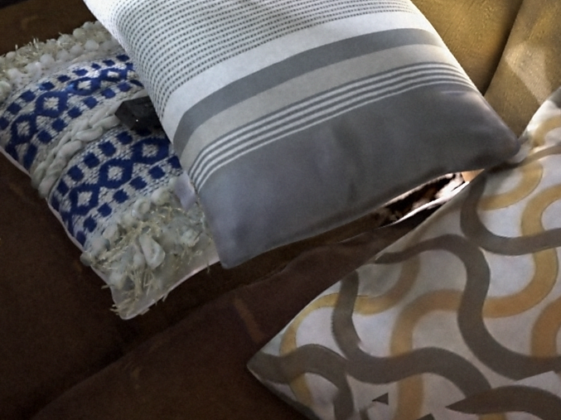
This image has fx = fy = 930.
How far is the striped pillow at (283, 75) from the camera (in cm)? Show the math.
Real span: about 30.7 cm
Endpoints: (161, 124), (426, 20)
Span in pixels = sqrt((426 - 161)^2 + (124 - 20)^2) = 285 px
Depth = focal length * real span / span in pixels = 930 * 30.7 / 285 = 100.2 cm
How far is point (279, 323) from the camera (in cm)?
98.2
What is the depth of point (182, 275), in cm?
92.4
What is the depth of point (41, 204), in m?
1.083
